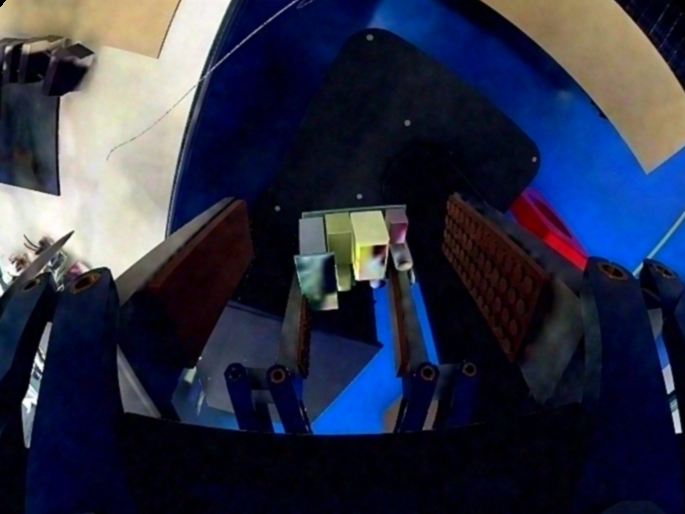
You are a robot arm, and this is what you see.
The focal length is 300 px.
How far must I push the gripper forward so the fingertips line up with the surface at (x=213, y=41) in m? Reply in plain English.

Something like 0.140 metres.

What lateral correction lines the TCP up with the surface at (x=213, y=41) in m? Reply in plain English.

From here, 0.101 metres to the left.

How much higher or lower than the tool line is the surface at (x=98, y=143), as seen by the wrist camera in m? Reply in plain English.

Jog 0.044 metres up.

Give the along-axis distance from the fingertip plane to the surface at (x=80, y=83). Report lengths in m. Reply in plain English.

Looks like 0.133 metres.

please estimate depth for the surface at (x=98, y=143)
Report lengths in m. Reply in plain English.

0.210 metres, roughly.

Identify whether the surface at (x=98, y=143) is left or right of the gripper in the image. Reply in plain English.

Left, that's it.

Give the up/down error between the gripper's forward axis and the surface at (x=80, y=83), measured in the wrist camera view. Report lengths in m. Reply in plain English.

Move 0.109 metres up.

